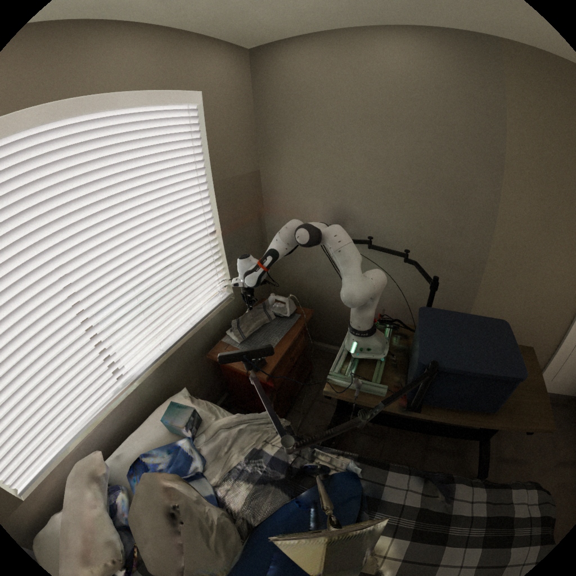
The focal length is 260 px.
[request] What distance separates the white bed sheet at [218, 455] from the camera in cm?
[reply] 86.9
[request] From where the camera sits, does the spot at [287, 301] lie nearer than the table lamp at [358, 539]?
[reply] No
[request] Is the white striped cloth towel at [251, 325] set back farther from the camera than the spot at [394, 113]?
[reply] Yes
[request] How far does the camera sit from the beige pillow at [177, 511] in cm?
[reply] 48.9
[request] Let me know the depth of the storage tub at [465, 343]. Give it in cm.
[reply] 85.0
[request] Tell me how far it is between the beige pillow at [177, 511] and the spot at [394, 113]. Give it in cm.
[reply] 194.4
